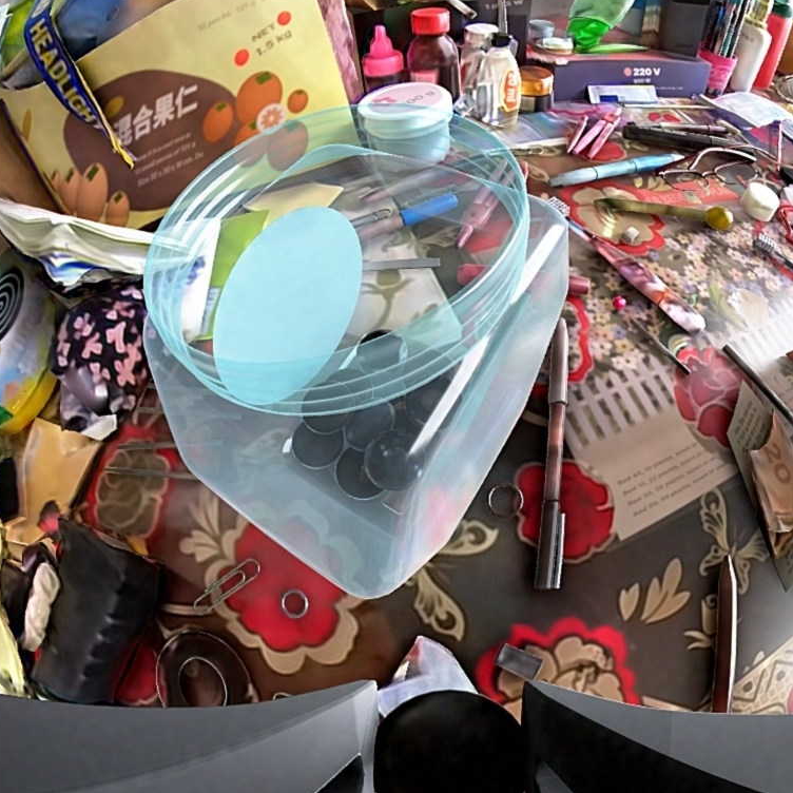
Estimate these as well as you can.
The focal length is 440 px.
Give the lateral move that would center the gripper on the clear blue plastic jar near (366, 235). My estimate is 4.0 cm left.
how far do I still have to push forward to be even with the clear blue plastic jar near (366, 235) Around 11.2 cm to go.
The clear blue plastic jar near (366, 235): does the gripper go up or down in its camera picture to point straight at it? Up, as the camera sees it.
